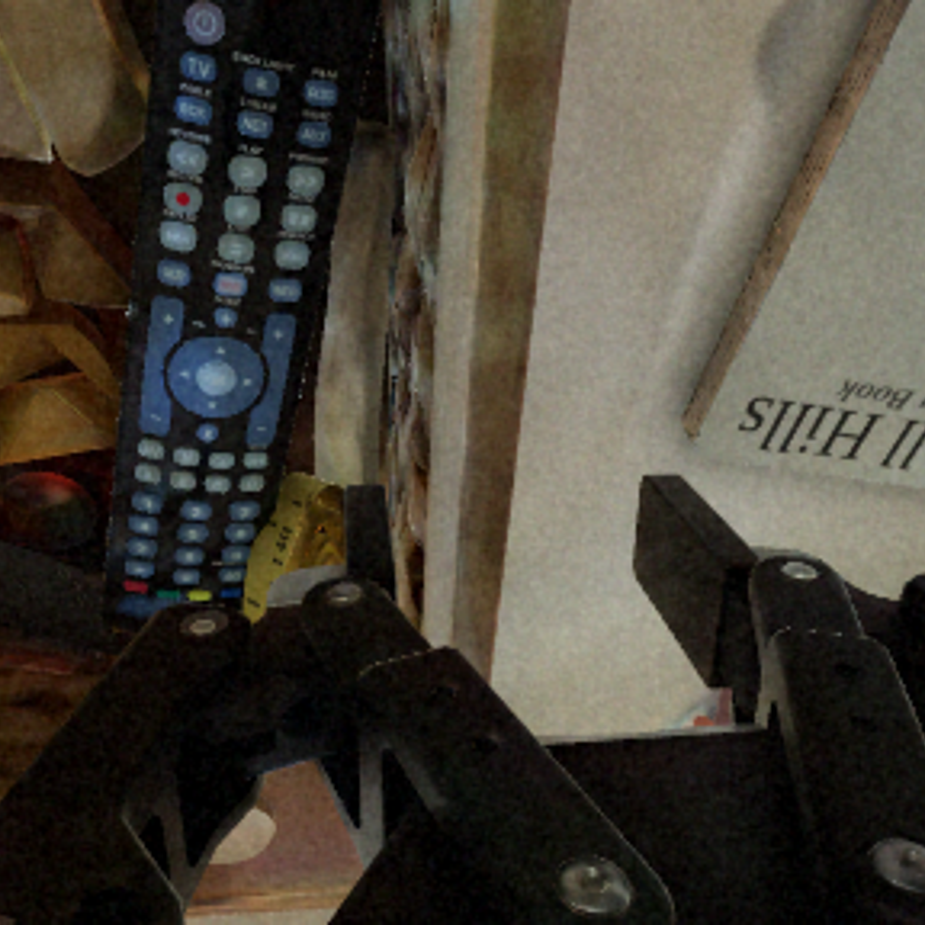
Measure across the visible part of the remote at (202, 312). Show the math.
True size ≈ 4.8 cm
Edges: (128, 306), (314, 323)
Size in pixels = √((314 - 128)² + (323 - 306)²) = 187 px
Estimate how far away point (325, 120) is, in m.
0.209
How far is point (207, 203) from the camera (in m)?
0.215
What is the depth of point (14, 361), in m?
0.247
